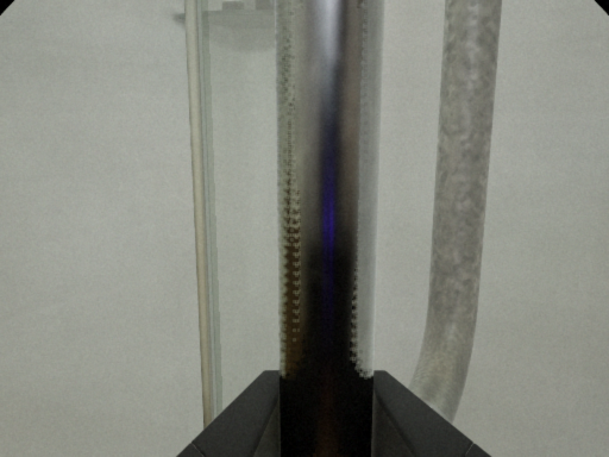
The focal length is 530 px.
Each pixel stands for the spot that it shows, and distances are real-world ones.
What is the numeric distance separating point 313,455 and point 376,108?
6.4cm

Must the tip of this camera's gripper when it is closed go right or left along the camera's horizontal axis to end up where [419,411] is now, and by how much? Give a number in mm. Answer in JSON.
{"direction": "right", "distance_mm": 18}

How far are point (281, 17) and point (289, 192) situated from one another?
0.093ft

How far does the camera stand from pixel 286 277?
0.311 feet

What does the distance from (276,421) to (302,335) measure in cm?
1.9

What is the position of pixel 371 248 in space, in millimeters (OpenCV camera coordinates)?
(12, 3, 94)

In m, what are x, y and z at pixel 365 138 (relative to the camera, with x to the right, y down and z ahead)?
(0.010, -0.015, 0.087)

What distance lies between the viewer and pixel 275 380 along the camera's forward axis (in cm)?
10.9

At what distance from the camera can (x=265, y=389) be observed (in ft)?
0.342

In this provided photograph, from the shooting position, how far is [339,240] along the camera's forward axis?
0.293 ft

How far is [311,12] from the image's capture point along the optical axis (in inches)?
3.22

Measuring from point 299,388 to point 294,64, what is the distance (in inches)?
2.25

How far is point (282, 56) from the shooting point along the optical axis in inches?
3.41

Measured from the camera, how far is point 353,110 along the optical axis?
0.085 meters

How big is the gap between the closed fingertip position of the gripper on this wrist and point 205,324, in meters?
0.085

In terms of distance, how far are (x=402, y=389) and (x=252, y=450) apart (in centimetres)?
3.6

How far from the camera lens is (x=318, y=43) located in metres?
0.082

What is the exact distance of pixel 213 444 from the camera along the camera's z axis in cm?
8.3

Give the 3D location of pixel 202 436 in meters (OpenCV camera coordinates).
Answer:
(-0.016, 0.034, 0.086)

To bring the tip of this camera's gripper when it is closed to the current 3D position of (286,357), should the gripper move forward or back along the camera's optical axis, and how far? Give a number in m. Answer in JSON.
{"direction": "back", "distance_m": 0.020}

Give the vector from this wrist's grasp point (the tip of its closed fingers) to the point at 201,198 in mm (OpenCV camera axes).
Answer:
(-38, -47, 66)
